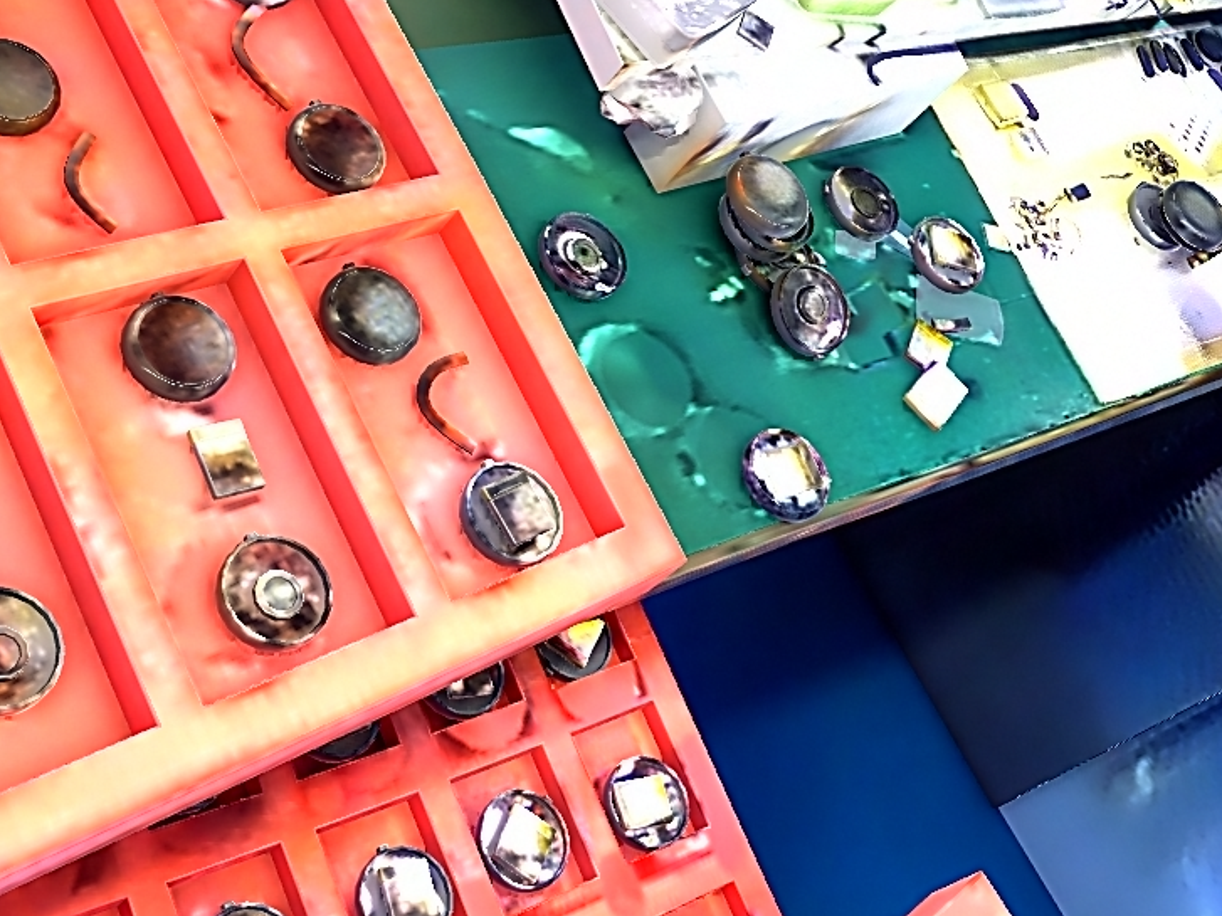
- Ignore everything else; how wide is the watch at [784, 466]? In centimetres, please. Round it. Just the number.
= 5
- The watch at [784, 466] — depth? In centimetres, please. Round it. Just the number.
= 93
